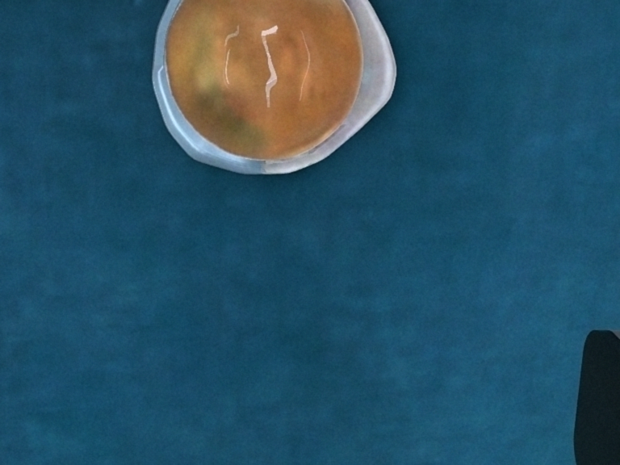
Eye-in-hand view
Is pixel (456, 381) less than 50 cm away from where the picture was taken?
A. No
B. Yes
B. Yes

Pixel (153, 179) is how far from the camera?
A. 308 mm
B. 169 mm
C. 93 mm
A. 308 mm

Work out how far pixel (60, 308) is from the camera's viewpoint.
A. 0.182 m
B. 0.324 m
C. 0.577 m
B. 0.324 m

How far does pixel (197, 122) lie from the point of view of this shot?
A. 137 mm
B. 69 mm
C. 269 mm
C. 269 mm

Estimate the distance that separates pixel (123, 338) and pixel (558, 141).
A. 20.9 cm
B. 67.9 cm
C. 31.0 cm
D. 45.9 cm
A. 20.9 cm

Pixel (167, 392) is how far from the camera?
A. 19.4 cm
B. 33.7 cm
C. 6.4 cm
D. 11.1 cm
B. 33.7 cm

